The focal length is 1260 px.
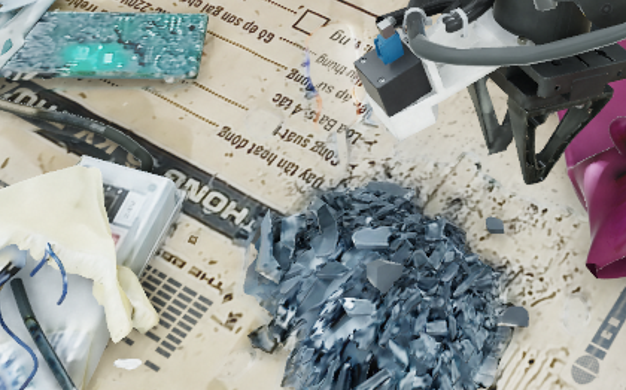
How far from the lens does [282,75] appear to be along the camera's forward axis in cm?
96.0

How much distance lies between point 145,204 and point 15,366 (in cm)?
13.8

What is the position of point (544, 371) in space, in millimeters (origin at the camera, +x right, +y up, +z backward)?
(147, -112, -799)

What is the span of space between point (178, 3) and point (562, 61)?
1.364ft

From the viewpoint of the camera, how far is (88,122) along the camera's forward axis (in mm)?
938

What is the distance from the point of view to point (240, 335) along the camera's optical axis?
32.84 inches

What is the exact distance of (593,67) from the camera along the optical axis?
0.686 metres

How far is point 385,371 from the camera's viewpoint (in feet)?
2.570

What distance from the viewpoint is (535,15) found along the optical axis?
0.685 metres

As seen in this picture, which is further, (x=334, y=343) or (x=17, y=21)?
(x=17, y=21)

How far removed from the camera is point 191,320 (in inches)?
33.23

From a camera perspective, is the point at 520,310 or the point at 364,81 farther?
the point at 520,310

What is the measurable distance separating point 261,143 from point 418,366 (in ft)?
0.733

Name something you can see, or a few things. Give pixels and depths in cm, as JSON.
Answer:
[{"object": "yellow glove", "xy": [9, 219], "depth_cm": 81.3}, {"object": "green circuit board", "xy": [70, 52], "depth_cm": 97.8}]

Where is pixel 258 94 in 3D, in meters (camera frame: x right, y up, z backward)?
(-0.041, 0.076, -0.951)

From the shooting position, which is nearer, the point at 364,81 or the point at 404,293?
the point at 364,81

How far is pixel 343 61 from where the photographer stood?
37.88 inches

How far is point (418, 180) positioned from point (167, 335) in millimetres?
206
